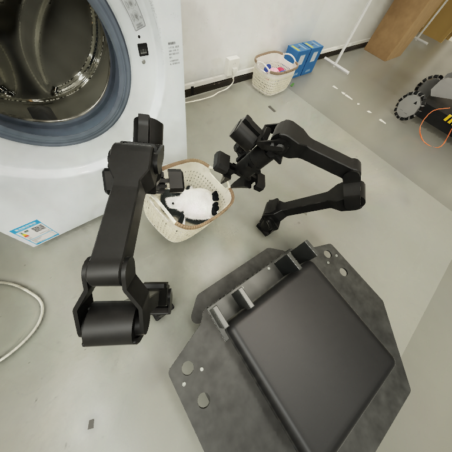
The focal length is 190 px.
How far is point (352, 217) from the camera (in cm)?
92.1
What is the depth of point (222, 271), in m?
0.704
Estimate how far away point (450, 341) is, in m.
0.715
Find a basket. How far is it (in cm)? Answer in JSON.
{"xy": [272, 75], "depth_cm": 117.5}
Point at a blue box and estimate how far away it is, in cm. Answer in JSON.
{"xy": [312, 61], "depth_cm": 147.7}
